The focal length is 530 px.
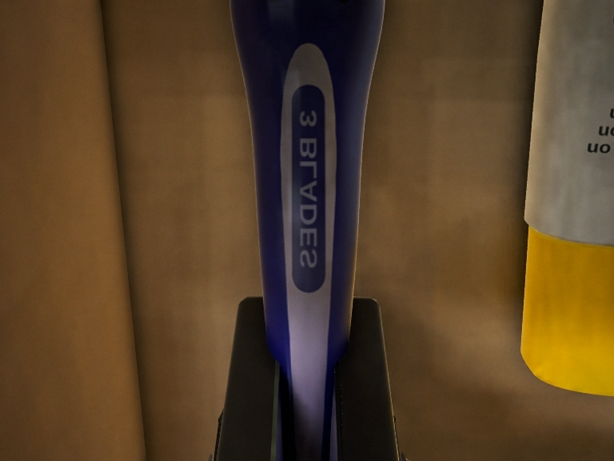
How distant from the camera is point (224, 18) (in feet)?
0.346

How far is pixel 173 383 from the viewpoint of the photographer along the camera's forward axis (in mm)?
133

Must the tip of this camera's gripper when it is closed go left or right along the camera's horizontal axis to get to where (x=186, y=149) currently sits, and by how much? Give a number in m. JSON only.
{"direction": "left", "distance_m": 0.026}

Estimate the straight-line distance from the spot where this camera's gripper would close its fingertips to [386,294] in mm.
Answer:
34

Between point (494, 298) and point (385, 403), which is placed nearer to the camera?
point (385, 403)

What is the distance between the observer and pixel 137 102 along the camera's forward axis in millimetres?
113

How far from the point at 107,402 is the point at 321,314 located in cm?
7.5

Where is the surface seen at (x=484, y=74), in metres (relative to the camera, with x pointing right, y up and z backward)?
(0.034, 0.030, -0.101)

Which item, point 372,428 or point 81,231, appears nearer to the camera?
point 372,428

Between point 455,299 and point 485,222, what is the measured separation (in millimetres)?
18

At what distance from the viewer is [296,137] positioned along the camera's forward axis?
0.219 feet

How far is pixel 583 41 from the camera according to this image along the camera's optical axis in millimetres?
81

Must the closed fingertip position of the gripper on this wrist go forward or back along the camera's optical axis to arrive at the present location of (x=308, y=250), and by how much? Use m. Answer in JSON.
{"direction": "back", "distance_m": 0.022}

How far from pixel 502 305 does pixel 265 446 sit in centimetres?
7.2

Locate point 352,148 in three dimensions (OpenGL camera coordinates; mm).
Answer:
(6, 11, -69)

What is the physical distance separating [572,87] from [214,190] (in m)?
0.072

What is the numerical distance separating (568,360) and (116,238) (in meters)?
0.096

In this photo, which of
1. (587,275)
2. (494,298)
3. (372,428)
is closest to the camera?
(372,428)

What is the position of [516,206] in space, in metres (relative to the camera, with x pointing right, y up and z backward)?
(0.042, 0.005, -0.107)

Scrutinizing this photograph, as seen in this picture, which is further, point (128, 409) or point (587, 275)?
point (128, 409)

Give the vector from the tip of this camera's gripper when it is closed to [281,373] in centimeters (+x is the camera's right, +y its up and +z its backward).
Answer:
(-0.3, -0.1, 1.9)

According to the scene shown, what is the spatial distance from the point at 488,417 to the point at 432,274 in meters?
0.037

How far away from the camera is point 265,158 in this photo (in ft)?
0.226

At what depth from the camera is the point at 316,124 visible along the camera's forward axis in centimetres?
6.7

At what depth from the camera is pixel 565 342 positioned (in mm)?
95

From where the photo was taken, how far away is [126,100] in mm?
114

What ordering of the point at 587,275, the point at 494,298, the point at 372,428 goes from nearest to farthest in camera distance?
the point at 372,428
the point at 587,275
the point at 494,298
